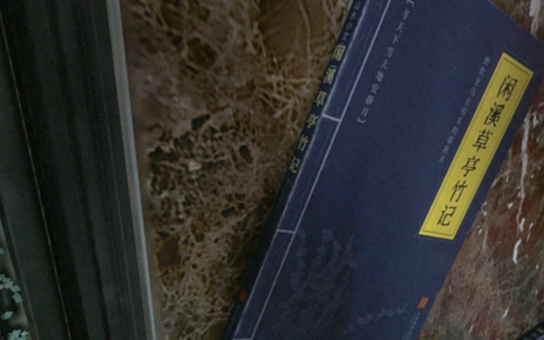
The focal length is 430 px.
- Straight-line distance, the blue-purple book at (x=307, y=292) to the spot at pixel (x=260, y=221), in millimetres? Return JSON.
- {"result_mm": 43}
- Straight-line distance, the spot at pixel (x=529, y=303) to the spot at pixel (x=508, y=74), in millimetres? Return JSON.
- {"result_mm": 220}
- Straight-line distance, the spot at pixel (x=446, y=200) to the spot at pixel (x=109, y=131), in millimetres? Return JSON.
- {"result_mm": 162}
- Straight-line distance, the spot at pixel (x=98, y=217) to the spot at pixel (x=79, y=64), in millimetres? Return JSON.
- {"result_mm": 60}
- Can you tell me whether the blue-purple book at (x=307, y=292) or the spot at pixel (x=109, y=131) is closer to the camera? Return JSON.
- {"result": "spot at pixel (x=109, y=131)"}
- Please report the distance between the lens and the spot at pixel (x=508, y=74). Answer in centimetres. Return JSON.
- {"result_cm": 20.9}
